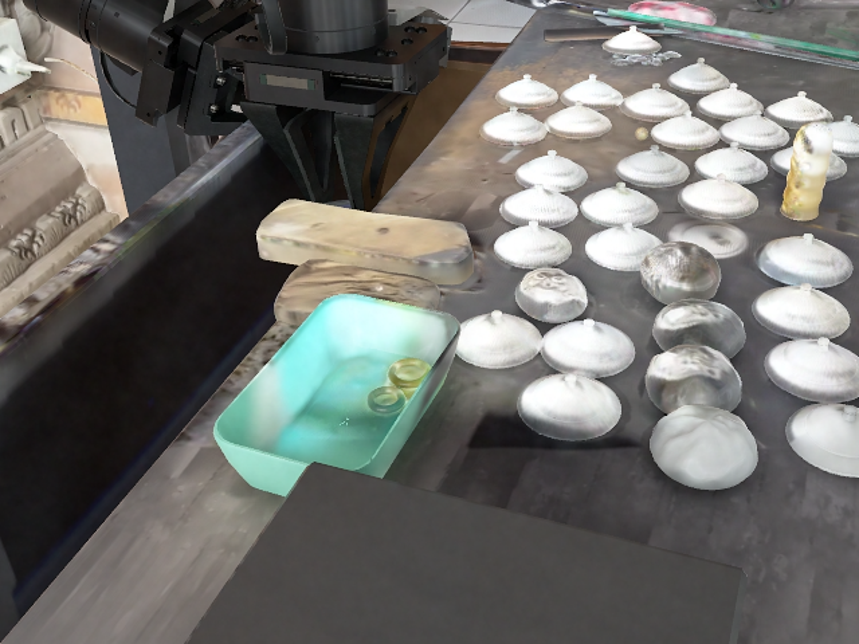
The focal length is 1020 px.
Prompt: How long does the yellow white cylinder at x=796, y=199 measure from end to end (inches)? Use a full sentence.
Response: Lengthwise, the yellow white cylinder at x=796, y=199 comes in at around 1.5 inches.

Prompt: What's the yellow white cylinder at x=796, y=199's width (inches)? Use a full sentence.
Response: The breadth of the yellow white cylinder at x=796, y=199 is about 0.5 inches.

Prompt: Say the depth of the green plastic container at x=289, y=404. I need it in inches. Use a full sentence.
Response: The distance between the camera and the green plastic container at x=289, y=404 comes out to 11.9 inches.

